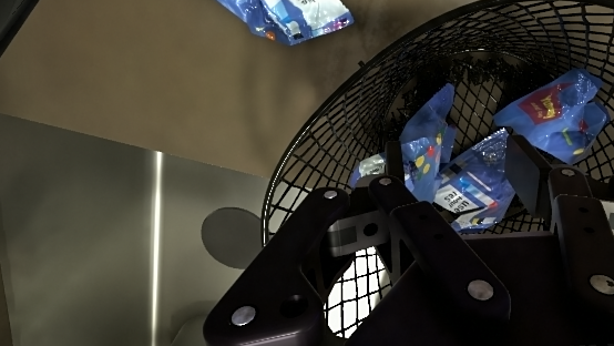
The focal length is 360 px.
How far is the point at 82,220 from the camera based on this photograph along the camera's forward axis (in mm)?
509

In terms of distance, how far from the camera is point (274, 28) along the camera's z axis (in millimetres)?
220

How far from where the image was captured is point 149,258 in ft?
2.18

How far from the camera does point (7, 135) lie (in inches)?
15.22

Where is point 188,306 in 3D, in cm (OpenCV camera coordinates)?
(-17.4, 21.4, 70.6)

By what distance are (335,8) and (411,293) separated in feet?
0.56

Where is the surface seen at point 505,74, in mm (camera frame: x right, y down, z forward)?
(126, -62, 193)

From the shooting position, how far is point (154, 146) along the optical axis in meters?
0.30

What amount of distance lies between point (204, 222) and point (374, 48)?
18.21 inches

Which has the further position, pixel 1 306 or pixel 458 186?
pixel 1 306

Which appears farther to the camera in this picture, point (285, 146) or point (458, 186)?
point (285, 146)

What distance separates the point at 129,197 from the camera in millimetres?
574

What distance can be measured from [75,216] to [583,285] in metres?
0.53

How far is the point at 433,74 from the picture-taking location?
206 mm

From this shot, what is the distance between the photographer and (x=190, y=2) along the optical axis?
239 millimetres

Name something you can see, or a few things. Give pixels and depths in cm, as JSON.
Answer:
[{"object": "wrapper", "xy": [427, 141], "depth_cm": 16.5}]

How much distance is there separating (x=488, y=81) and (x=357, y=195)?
135mm
